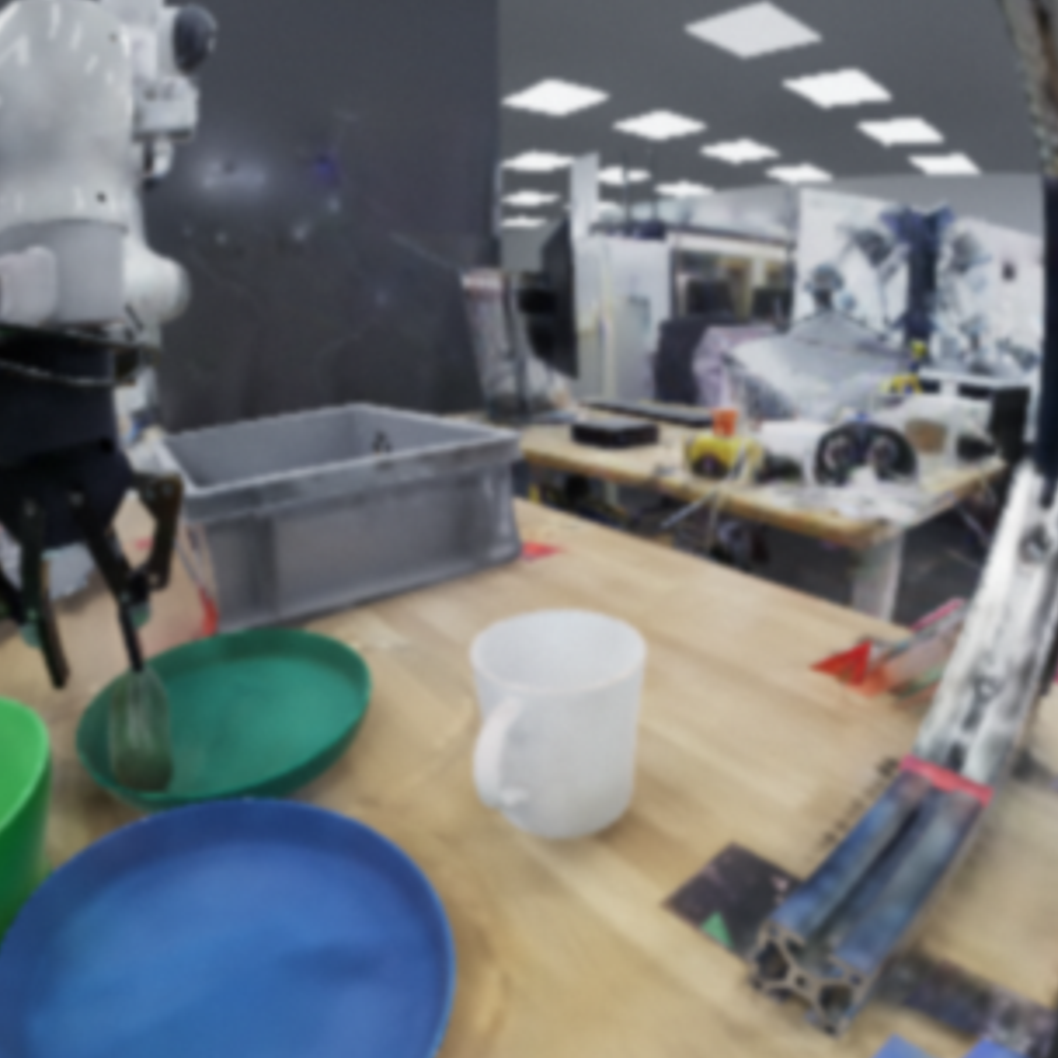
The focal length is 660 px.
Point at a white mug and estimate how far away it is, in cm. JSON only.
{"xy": [565, 722], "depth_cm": 24.3}
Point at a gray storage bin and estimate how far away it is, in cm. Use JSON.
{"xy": [321, 523], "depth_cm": 47.8}
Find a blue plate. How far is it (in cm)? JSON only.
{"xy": [217, 934], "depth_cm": 20.4}
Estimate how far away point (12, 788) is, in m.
0.232
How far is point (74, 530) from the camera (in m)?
0.264
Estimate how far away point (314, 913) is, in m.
0.221
